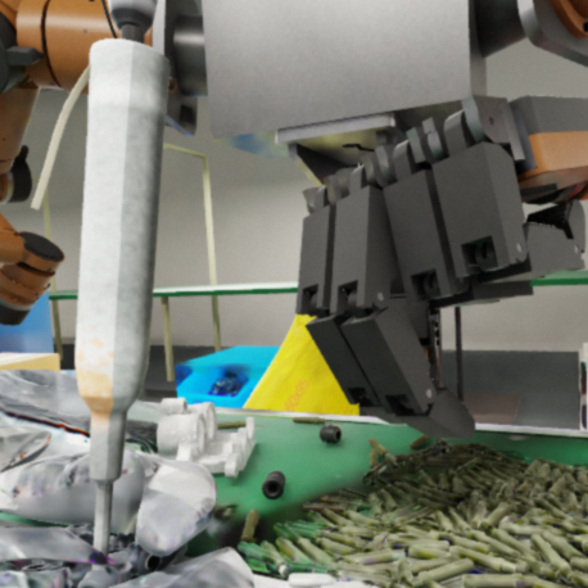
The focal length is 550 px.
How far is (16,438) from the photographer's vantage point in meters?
0.356

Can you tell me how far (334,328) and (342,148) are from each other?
522mm

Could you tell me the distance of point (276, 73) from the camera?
0.682 metres

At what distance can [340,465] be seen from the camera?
393 millimetres

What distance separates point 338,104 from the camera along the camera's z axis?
0.649m

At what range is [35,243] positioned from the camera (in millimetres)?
898

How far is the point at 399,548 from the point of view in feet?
0.856

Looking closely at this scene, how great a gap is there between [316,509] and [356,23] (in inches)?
21.37

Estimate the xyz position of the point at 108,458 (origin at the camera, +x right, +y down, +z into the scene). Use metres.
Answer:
(-0.084, 0.075, 0.253)

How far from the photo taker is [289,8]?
0.669 meters

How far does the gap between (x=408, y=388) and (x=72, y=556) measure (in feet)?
0.535

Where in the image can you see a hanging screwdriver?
(129, 203)

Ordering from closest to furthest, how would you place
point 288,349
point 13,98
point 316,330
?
point 316,330
point 13,98
point 288,349

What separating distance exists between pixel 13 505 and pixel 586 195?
15.71 inches

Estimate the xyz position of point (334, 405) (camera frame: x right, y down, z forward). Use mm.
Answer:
(93, 251, 1221)

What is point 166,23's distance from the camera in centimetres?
72.8

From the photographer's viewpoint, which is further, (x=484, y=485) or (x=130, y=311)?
(x=484, y=485)

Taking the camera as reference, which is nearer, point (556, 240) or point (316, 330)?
point (556, 240)
